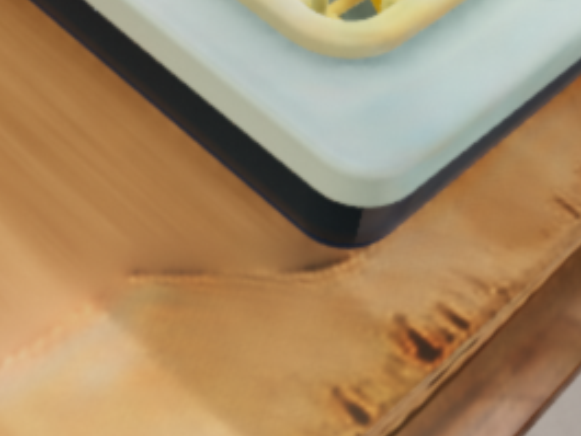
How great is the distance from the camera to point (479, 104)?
0.281 metres

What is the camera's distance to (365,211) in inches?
12.75

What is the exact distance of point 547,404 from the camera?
346 millimetres

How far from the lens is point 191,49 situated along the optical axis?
283 millimetres

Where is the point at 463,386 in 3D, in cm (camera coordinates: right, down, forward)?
(5.1, 4.9, 34.3)

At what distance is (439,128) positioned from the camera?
27.5 centimetres

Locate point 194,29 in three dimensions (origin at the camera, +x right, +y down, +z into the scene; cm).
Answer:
(-2.4, -4.7, 28.7)

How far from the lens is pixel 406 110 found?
0.277m

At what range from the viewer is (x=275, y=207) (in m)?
0.347

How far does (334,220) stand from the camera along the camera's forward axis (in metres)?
0.328

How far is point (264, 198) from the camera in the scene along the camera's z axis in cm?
34.9
